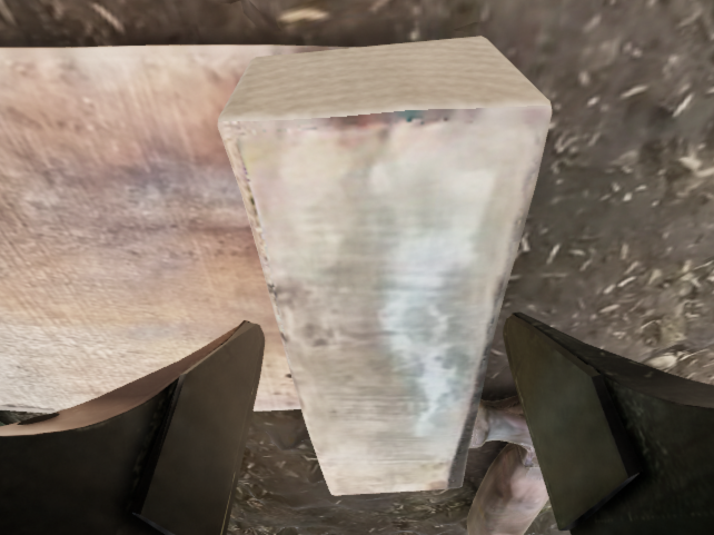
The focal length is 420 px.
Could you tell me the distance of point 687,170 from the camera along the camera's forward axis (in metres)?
0.149

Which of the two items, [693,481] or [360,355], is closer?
[693,481]

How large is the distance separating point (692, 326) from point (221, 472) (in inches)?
8.77

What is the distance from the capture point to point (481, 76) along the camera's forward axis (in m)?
0.079

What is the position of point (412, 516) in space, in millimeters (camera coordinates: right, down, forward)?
(47, 209, 344)

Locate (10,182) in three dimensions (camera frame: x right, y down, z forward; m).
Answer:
(-0.109, -0.027, 0.137)

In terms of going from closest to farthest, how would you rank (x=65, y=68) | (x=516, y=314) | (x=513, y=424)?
(x=65, y=68) → (x=516, y=314) → (x=513, y=424)

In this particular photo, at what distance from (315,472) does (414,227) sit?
0.252 m

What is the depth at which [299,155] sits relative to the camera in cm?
7.8

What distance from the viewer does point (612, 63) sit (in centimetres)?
12.6

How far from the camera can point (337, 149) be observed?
0.077 metres

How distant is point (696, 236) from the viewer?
0.539 ft

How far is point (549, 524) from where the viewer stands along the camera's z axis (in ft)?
1.178

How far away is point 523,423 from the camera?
0.208 metres

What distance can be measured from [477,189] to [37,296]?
177 millimetres

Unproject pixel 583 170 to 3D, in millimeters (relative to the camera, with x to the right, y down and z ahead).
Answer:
(84, -36, 151)

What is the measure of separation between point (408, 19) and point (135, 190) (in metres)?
0.100

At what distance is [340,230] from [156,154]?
75 millimetres

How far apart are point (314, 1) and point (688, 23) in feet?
0.357

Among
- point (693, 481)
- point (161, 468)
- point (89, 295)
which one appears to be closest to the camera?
point (693, 481)

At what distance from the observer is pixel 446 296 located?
101mm

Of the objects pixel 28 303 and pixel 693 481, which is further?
pixel 28 303

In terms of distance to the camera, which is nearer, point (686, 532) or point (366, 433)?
point (686, 532)
